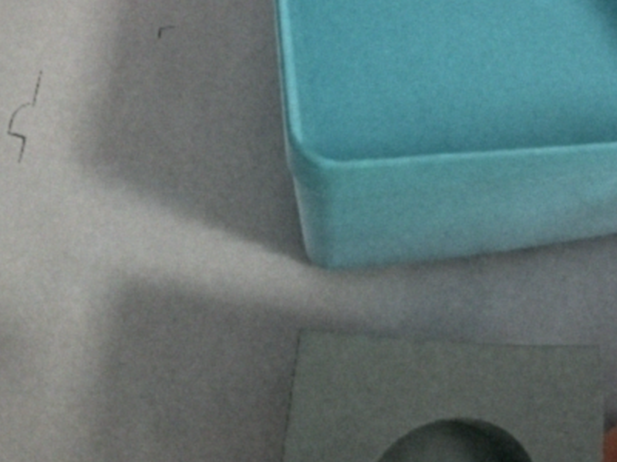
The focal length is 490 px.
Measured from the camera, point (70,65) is twenty-seven centimetres away.
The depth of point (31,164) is twenty-four centimetres.
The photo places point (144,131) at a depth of twenty-five centimetres.
